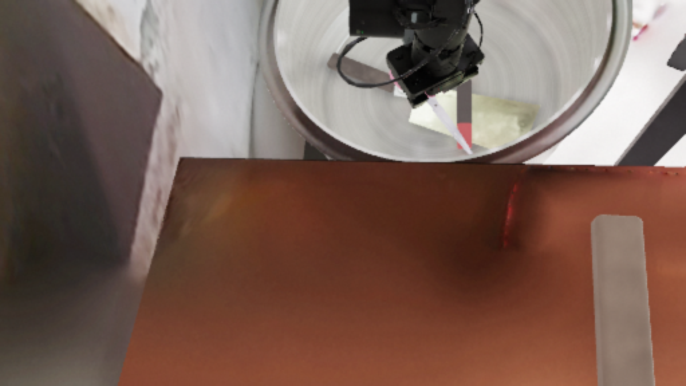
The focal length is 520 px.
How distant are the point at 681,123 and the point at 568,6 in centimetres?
21.1

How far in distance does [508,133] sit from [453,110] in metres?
0.084

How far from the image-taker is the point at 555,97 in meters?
0.741

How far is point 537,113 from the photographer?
738 mm

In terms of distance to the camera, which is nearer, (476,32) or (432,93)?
(432,93)

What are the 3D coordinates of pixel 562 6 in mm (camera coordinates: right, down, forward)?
(299, -255, 714)

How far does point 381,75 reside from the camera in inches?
31.03

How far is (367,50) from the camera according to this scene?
2.707 feet

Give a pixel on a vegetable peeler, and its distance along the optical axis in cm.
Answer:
(465, 105), 74.3 cm

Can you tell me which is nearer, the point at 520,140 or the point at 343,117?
the point at 520,140

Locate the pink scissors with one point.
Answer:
[460, 137]

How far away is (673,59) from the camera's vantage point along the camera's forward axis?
4.010 ft

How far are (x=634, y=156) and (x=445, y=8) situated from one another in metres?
0.497

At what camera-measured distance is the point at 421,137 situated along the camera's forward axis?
75.9cm

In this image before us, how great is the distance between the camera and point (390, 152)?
76.1 centimetres

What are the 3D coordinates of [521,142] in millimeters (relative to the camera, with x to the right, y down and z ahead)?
(185, -52, 541)

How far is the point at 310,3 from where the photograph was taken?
736mm

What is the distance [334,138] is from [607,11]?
32.9 cm

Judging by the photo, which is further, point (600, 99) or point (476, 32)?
point (476, 32)
